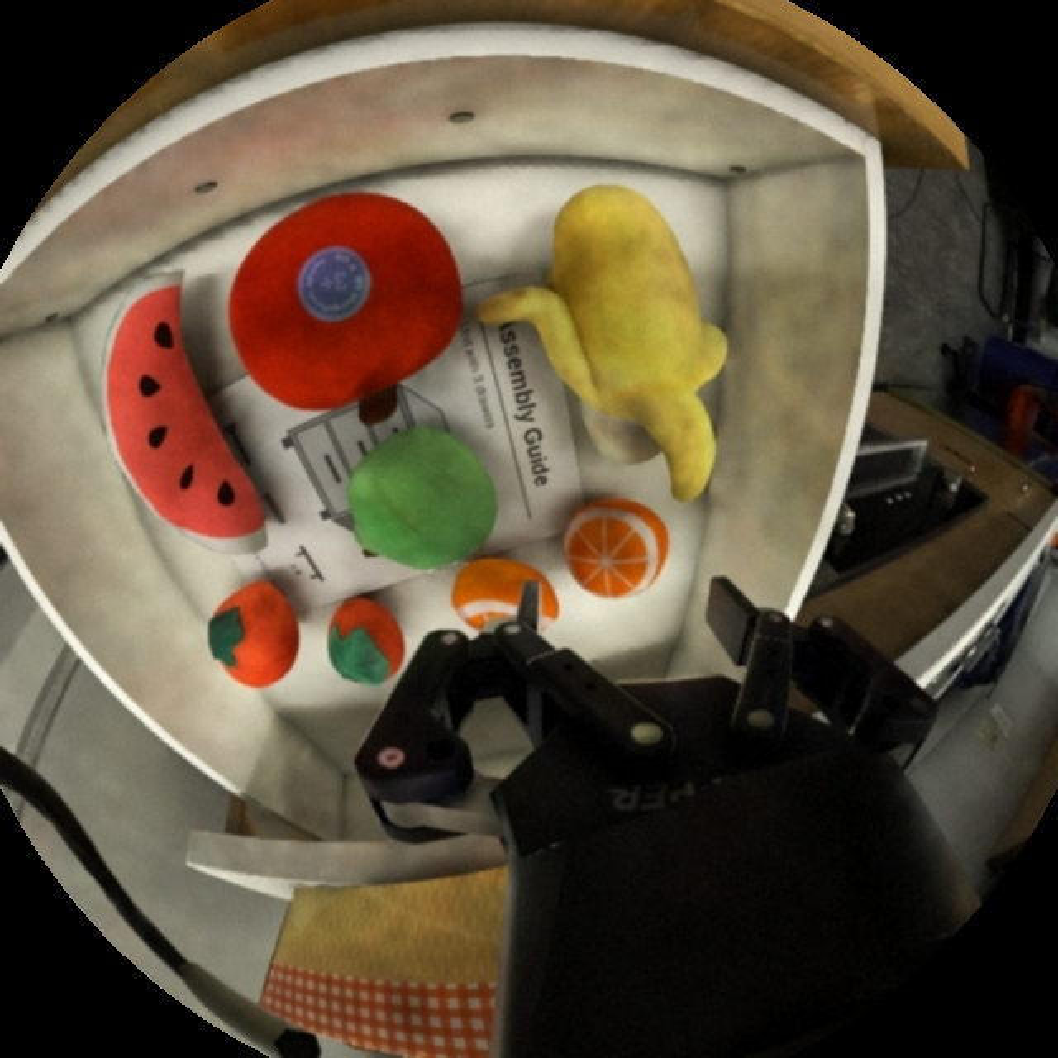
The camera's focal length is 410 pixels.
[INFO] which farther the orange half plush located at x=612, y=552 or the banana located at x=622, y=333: orange half plush
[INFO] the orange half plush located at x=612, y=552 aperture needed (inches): 2.2
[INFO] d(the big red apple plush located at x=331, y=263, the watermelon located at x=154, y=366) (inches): 3.6
